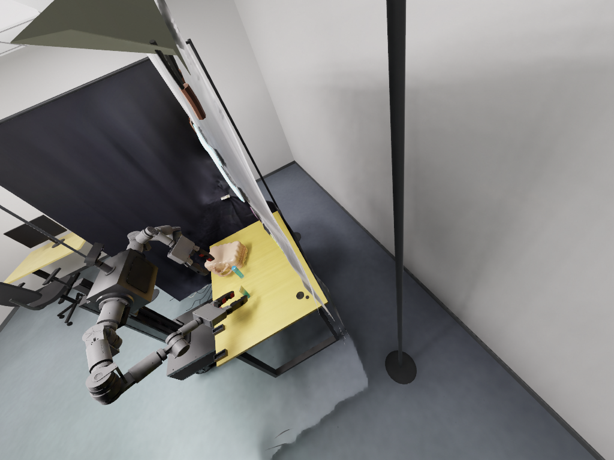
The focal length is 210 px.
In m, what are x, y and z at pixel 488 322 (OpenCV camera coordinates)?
(1.164, 0.594, 1.350)

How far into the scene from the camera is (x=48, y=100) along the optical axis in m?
1.35

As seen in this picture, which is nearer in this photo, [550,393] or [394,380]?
[550,393]

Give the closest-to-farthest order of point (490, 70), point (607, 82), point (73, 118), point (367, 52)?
point (607, 82)
point (490, 70)
point (367, 52)
point (73, 118)

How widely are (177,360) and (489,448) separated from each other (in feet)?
7.24

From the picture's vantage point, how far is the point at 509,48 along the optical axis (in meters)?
0.64

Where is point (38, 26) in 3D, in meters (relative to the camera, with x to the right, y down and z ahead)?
(-0.208, -0.158, 0.162)

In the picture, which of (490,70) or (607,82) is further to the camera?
(490,70)

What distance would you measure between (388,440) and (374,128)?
2.06 meters

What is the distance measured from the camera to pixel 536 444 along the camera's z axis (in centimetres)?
117.8

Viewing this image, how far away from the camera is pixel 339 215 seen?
2967 mm

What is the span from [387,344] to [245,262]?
53.72 inches

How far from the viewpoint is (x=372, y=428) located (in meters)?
1.42

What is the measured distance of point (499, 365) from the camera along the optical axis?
4.722 feet

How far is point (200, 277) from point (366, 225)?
217.4 cm

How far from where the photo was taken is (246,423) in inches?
64.83

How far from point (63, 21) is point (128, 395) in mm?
3087

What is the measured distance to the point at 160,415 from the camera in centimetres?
187.7

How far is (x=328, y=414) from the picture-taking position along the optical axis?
1534mm

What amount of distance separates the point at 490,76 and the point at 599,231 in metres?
0.60

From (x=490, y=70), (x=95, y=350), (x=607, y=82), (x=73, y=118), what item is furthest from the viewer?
(x=73, y=118)

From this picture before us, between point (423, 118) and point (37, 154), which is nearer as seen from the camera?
point (423, 118)

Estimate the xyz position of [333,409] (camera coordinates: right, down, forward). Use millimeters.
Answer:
(196, 1323, 1545)
